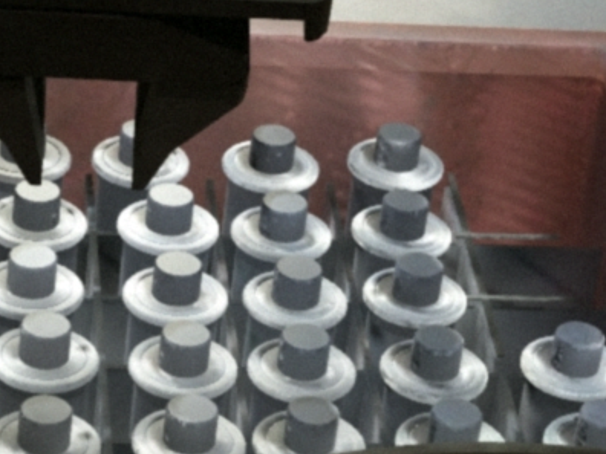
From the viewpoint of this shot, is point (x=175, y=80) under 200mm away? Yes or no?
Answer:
no
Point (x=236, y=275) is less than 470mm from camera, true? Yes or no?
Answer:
no
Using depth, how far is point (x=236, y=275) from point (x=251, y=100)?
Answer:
73mm
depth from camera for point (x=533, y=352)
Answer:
828mm
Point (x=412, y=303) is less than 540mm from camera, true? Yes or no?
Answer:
no
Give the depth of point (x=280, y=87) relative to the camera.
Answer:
923mm
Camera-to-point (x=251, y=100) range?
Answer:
924mm
